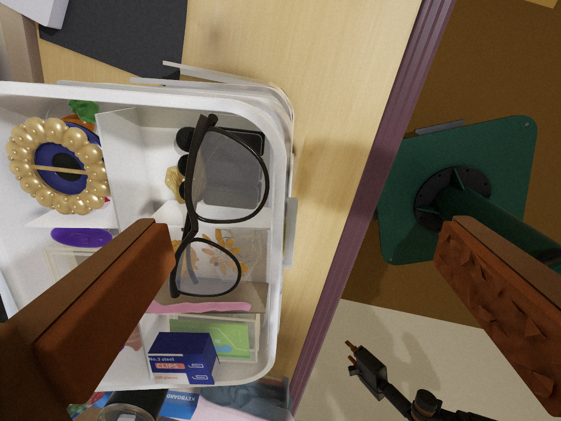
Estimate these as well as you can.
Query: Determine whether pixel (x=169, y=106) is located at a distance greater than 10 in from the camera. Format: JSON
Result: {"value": false}
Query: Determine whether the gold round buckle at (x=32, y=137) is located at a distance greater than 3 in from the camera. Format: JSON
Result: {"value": true}
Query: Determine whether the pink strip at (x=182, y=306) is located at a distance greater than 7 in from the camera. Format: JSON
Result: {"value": true}
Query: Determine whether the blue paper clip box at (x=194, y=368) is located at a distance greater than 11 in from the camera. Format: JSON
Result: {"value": false}
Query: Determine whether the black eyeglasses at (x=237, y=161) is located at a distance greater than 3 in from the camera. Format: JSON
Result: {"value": true}
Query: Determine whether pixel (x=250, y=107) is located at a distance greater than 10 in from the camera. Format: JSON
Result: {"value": false}
